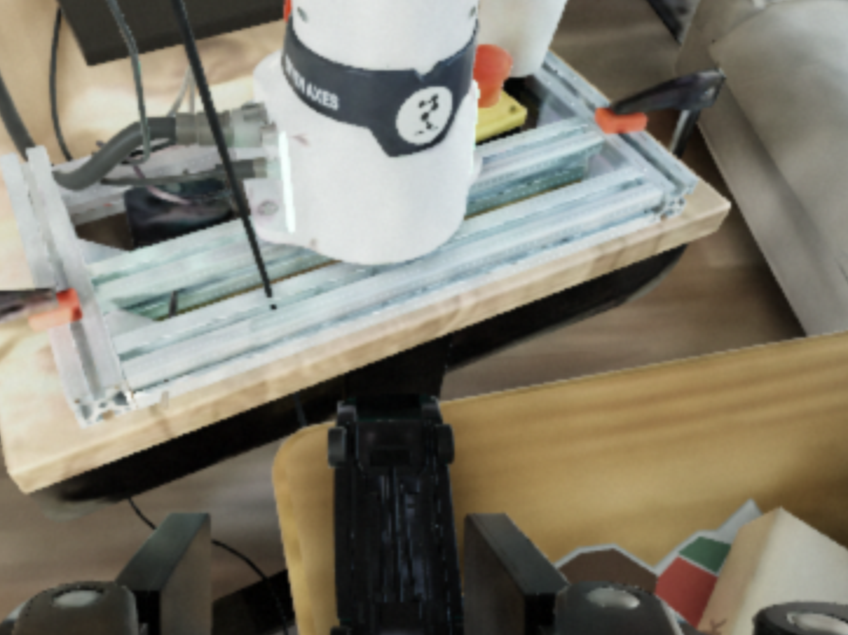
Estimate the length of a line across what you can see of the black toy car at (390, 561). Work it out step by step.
Real size ≈ 2.5 cm
Endpoints: (335, 562), (459, 560)
Apparent size = sqrt((459 - 335)^2 + (562 - 560)^2) = 124 px
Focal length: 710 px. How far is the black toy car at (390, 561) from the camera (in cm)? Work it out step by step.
Depth = focal length * real size / apparent size = 710 * 2.5 / 124 = 14.3 cm
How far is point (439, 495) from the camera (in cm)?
15.0
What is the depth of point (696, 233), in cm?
61.7
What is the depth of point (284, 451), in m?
0.176
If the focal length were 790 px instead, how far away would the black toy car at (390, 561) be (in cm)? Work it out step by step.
Depth = focal length * real size / apparent size = 790 * 2.5 / 124 = 15.9 cm
